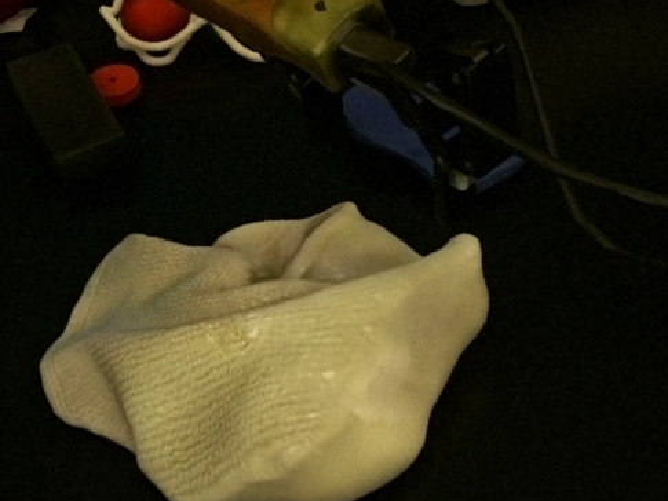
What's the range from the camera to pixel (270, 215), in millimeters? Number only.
962

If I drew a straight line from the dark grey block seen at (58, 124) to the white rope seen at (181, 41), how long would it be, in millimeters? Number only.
119

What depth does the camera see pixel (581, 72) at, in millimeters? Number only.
1037

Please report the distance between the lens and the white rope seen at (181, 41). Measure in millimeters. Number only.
1076

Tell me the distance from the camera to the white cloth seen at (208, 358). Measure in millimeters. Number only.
791

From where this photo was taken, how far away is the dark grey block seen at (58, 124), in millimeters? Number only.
1008

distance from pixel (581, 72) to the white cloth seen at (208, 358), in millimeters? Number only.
379

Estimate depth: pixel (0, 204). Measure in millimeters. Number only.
995

